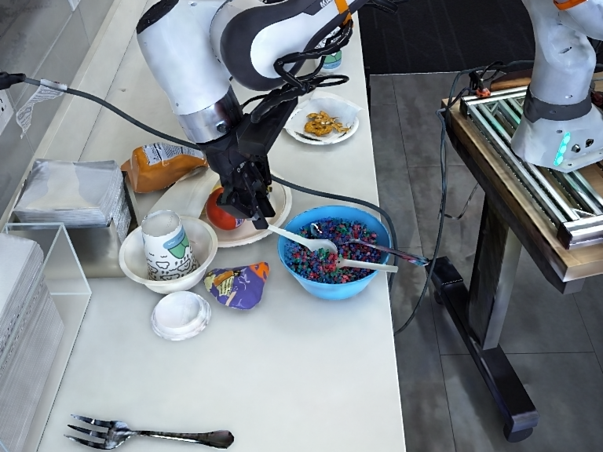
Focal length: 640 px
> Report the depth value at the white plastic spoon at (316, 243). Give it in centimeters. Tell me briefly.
101.0 cm or so.
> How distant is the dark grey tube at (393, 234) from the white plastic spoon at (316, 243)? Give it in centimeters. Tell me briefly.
Just about 22.7 cm.
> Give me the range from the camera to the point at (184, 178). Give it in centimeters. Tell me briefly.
That's 119.5 cm.
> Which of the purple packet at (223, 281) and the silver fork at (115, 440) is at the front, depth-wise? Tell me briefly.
The silver fork is nearer the lens.
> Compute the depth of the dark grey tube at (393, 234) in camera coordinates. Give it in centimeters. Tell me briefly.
Its depth is about 118.4 cm.
